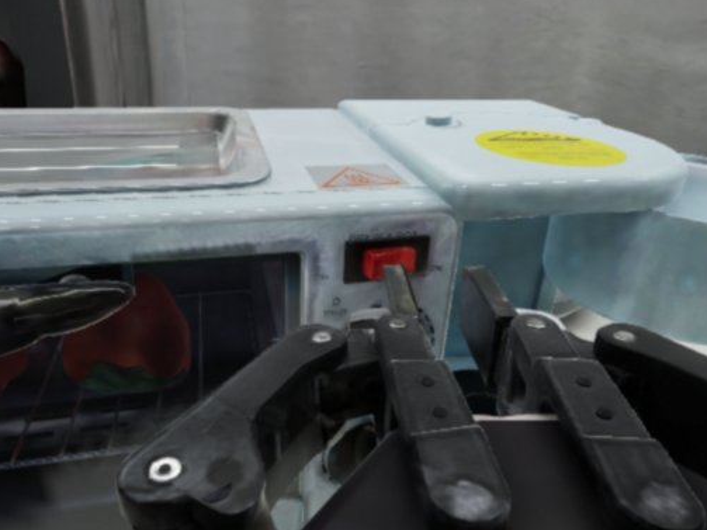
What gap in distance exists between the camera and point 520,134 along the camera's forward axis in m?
0.260

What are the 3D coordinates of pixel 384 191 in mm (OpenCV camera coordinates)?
(11, -26, 189)

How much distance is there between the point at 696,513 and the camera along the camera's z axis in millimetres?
71

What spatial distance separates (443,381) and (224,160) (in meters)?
0.183

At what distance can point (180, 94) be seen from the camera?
106.7cm

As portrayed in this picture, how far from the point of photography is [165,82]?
1.061m

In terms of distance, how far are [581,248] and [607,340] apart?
5.27 inches

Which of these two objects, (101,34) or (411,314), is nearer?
(411,314)

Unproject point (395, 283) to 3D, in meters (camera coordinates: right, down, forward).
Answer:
(0.012, 0.005, 0.154)

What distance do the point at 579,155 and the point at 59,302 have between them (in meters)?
0.206

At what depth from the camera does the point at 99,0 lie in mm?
1003

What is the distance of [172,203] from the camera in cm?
16.9

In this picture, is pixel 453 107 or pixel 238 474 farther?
pixel 453 107

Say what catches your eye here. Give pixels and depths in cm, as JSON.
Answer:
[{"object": "silver tray", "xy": [127, 151], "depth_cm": 25.6}]

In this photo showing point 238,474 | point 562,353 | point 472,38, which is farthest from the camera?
point 472,38

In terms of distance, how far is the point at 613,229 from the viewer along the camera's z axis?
22.7 centimetres

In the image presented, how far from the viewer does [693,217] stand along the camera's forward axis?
0.948 feet

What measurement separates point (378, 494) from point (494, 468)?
0.018 meters
